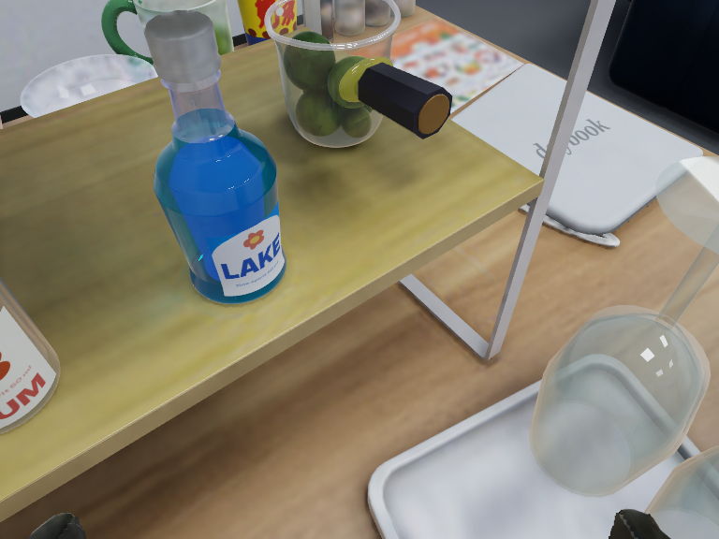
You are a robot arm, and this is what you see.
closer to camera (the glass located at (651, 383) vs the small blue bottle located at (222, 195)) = The small blue bottle.
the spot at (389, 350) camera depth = 40.4 centimeters.
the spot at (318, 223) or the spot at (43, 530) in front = The spot at (43, 530).
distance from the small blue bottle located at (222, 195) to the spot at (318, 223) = 7.7 centimeters.
